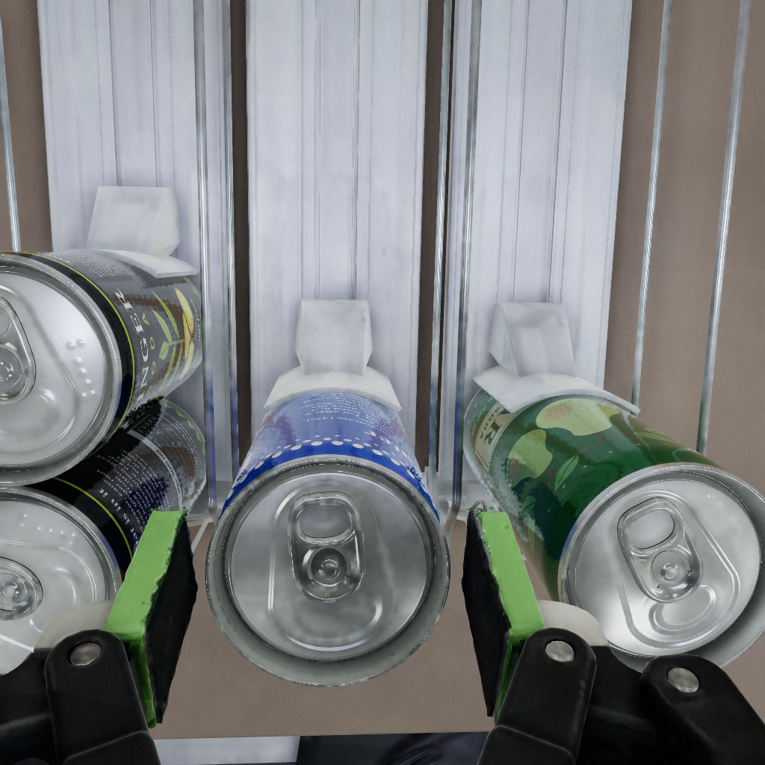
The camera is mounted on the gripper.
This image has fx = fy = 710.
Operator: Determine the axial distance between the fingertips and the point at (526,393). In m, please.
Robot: Looks like 0.067 metres.
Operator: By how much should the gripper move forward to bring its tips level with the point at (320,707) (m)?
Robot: Approximately 0.088 metres.
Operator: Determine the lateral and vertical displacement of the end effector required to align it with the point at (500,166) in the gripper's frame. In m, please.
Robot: The gripper should go 0.062 metres right and 0.063 metres up.
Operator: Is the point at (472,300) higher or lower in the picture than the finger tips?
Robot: In the picture, the point at (472,300) appears higher than the finger tips.
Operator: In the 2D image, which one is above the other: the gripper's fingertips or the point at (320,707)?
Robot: In the 2D image, the gripper's fingertips are above the point at (320,707).
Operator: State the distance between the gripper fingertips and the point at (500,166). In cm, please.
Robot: The point at (500,166) is 16.5 centimetres away.
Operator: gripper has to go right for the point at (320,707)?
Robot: no
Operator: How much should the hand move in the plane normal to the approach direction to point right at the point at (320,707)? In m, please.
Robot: Aligning the claw with the point at (320,707) in the gripper's own frame takes 0.012 metres left and 0.158 metres down.
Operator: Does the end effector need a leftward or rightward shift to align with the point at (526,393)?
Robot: The point at (526,393)? right.
